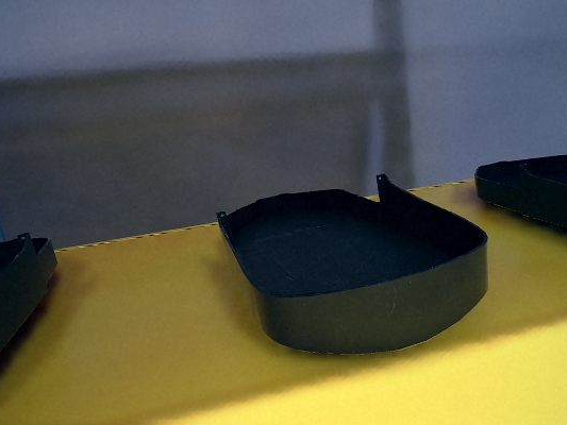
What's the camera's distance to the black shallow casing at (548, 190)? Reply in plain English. Around 36.1 cm.
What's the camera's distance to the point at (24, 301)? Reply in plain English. Around 29.7 cm.
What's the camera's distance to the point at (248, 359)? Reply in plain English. Around 24.5 cm.
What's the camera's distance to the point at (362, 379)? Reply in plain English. Around 21.3 cm.
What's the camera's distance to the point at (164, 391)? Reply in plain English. Around 22.7 cm.
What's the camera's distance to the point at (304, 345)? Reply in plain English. Around 22.6 cm.
